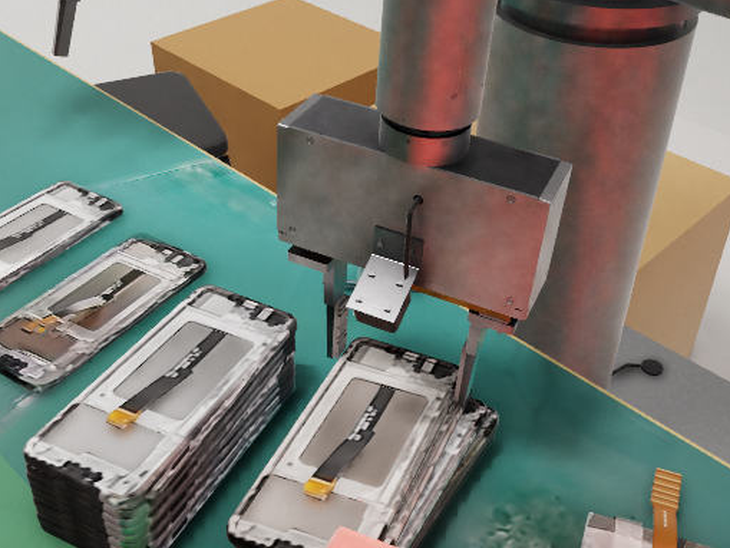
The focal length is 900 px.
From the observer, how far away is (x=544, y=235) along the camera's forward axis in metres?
0.43

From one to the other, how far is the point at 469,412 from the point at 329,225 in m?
0.15

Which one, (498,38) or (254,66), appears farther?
(254,66)

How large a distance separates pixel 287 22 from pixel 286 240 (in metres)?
1.58

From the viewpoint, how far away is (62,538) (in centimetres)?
50.6

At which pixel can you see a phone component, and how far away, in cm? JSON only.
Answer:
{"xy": [105, 428], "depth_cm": 50.1}

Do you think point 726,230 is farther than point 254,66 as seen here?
No

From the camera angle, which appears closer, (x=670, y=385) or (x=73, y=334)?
(x=73, y=334)

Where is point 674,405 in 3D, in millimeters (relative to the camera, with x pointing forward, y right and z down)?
(1111, 385, 163)

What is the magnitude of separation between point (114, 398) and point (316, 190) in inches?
6.67

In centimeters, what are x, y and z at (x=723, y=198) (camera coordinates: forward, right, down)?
(144.2, 58.1, -12.2)

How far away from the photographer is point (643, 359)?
1.18 m

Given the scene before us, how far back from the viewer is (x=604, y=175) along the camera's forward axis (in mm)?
689

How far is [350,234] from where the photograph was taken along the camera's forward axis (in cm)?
48.1

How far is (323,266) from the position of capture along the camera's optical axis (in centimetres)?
50.5

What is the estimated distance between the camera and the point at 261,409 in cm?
56.2

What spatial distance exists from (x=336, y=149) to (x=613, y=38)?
27.8 cm

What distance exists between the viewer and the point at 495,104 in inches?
27.62
